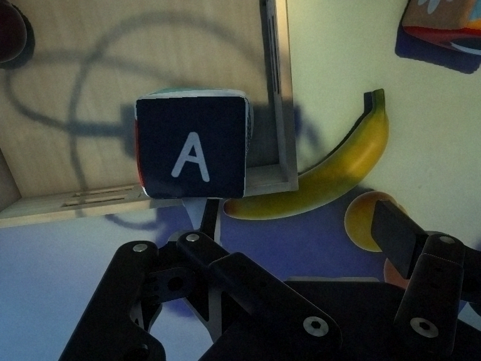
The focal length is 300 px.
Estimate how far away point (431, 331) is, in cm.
6.9
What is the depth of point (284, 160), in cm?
25.7
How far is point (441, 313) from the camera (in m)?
0.074
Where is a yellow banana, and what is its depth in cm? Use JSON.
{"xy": [333, 182], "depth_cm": 27.3}
